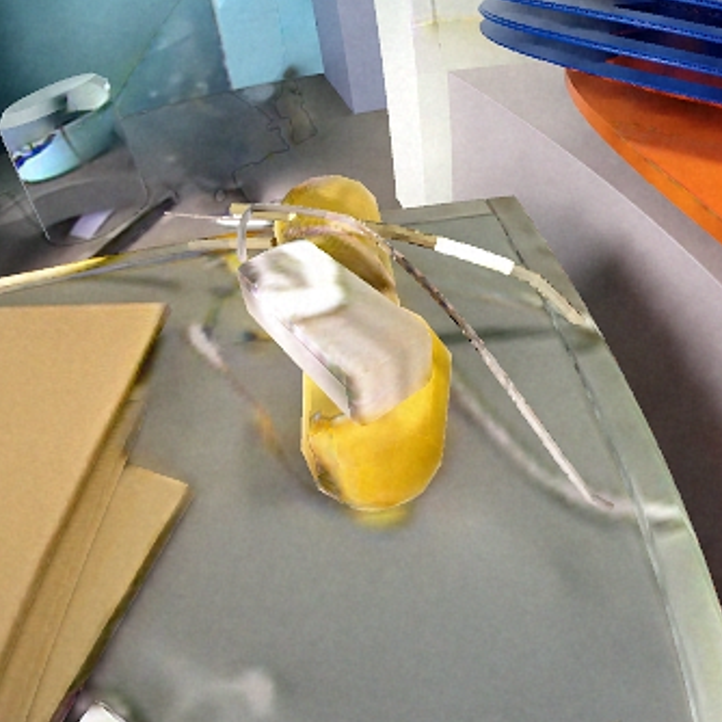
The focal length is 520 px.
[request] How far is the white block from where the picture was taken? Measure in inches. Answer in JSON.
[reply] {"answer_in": 5.5}
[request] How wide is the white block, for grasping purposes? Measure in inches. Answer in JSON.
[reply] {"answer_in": 1.3}
